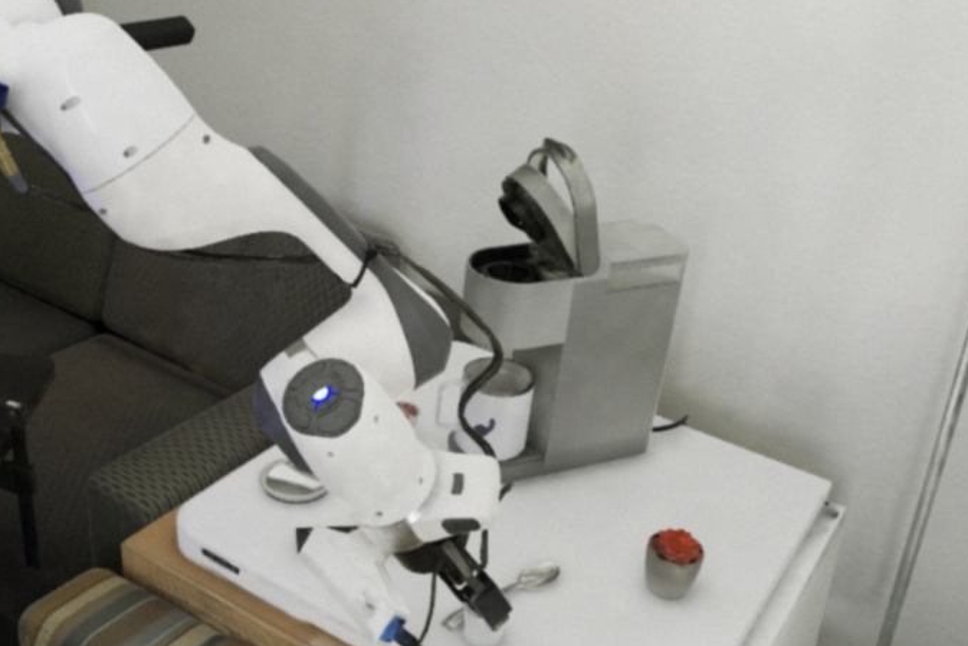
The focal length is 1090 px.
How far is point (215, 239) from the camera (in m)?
0.865
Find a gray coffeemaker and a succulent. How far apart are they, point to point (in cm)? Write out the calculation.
Gray coffeemaker: at (599, 358), depth ≈ 131.8 cm
Succulent: at (681, 563), depth ≈ 116.0 cm
Offset across the image ≈ 22.3 cm
Depth offset = 131.8 - 116.0 = 15.8 cm
Total distance = √(offset across the image² + depth offset²) = √(22.3² + 15.8²) = 27.3 cm
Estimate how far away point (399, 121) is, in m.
1.847
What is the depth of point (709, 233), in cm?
160.8
